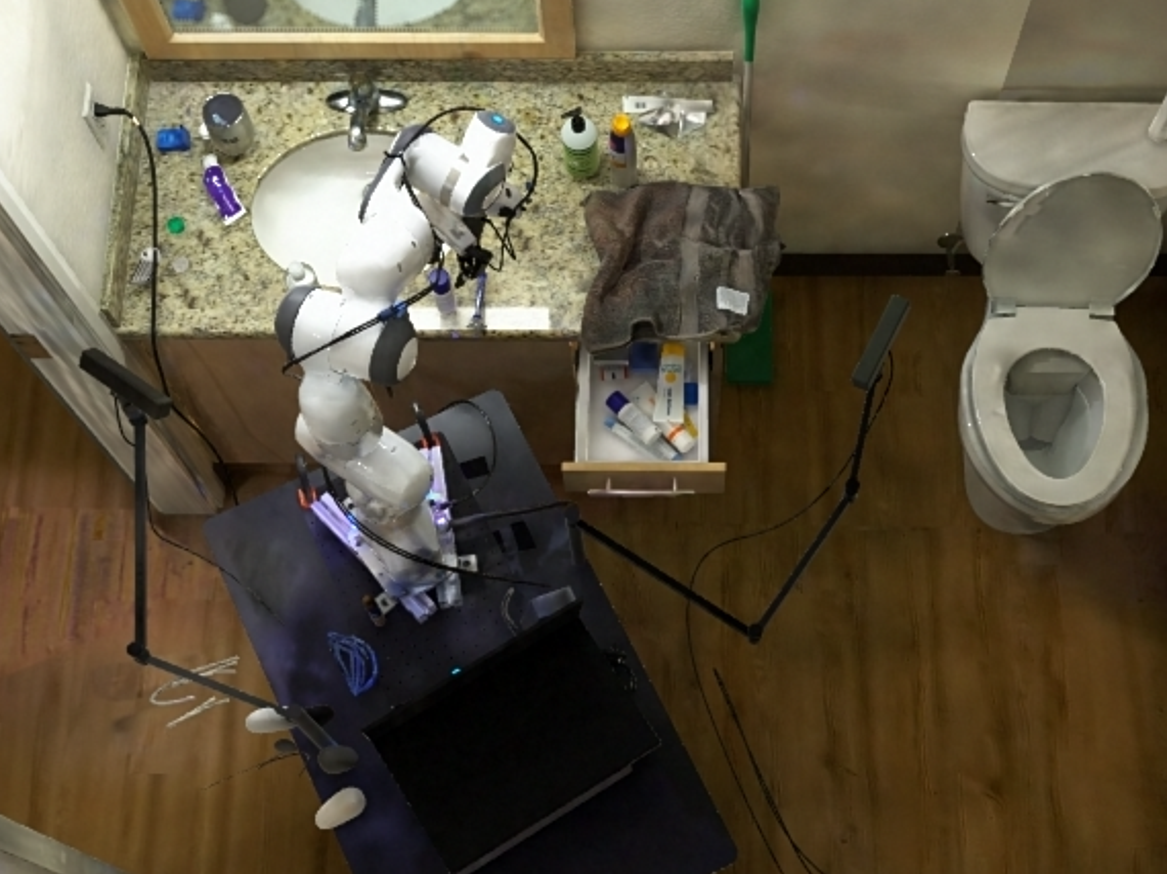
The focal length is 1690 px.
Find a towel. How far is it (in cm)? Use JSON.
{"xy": [688, 232], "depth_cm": 321.7}
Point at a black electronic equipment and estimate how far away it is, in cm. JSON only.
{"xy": [476, 799], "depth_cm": 286.2}
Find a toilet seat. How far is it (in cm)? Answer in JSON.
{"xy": [987, 387], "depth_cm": 356.5}
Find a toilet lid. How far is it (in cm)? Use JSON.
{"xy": [1065, 242], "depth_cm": 343.5}
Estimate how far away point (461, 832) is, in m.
2.85
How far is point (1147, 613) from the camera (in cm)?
383.7
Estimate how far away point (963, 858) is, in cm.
366.8
